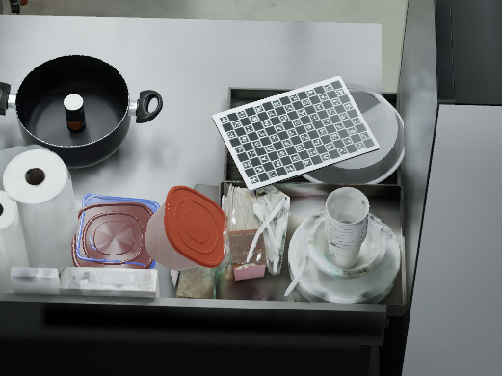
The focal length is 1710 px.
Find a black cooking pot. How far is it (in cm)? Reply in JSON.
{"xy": [43, 87], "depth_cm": 374.4}
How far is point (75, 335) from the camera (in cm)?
344.6
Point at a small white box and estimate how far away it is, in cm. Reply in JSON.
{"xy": [23, 278], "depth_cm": 330.8}
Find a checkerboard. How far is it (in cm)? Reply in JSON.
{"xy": [281, 122], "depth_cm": 359.4}
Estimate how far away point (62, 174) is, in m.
3.309
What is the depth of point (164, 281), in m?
3.486
